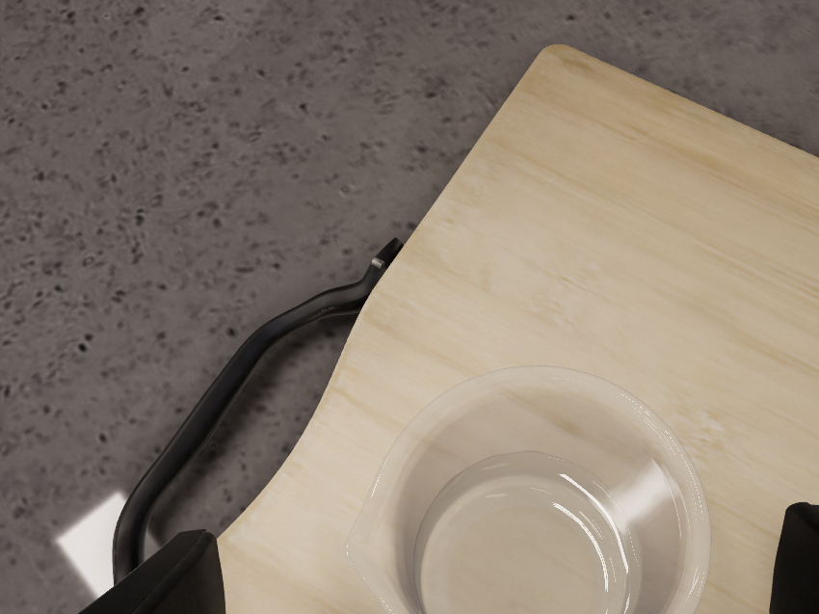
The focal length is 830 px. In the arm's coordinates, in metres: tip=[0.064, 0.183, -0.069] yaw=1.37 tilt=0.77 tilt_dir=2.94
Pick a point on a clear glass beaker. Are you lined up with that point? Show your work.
Clear glass beaker: at (560, 546)
Where the gripper would land if lowered vertically: (502, 586)
Error right in the image: about 0.012 m
Error up in the image: about 0.007 m
Image right, in the arm's axes = (cos(yaw), sin(yaw)) = (cos(1.37), sin(1.37)) = (0.199, 0.980)
Image up, in the arm's axes = (-sin(yaw), cos(yaw)) = (-0.980, 0.199)
Move = error right * image right + error up * image up = 0.012 * (0.199, 0.980) + 0.007 * (-0.980, 0.199) = (-0.004, 0.013) m
Goal = tip + move = (0.064, 0.183) + (-0.004, 0.013) = (0.060, 0.196) m
Length of the move = sqrt((-0.004)^2 + 0.013^2) = 0.014 m
Lined up (within 0.02 m)? 0.014 < 0.02, so yes
